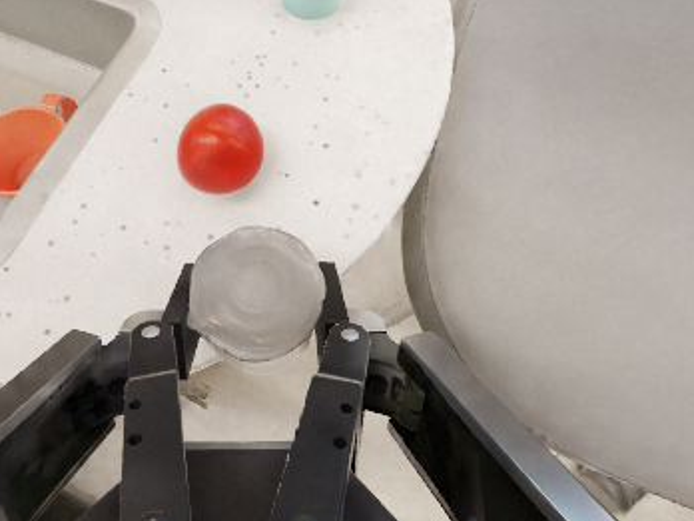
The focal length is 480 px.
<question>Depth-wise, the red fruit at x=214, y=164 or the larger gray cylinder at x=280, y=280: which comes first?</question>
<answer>the larger gray cylinder</answer>
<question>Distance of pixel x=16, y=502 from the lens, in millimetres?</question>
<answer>105 millimetres</answer>
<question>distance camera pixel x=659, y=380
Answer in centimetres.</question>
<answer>33.1 centimetres</answer>
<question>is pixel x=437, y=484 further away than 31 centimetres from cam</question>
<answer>no</answer>
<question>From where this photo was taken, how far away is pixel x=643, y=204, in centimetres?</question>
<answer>35.2 centimetres</answer>
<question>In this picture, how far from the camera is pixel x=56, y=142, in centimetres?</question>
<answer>21.6 centimetres</answer>
